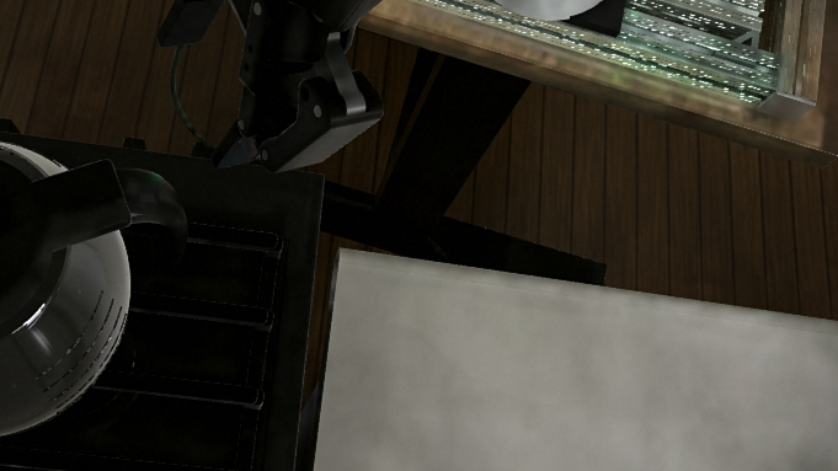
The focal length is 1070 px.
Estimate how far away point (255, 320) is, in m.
0.667
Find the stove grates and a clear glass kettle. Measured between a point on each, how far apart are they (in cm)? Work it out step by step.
Stove grates: at (193, 306), depth ≈ 66.4 cm
Clear glass kettle: at (47, 255), depth ≈ 53.0 cm
Offset in the image plane ≈ 6.9 cm
Depth offset = 66.4 − 53.0 = 13.4 cm
Distance = √(offset in the image plane² + depth offset²) = √(6.9² + 13.4²) = 15.1 cm
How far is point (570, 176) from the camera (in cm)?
180.1
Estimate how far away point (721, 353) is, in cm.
74.8
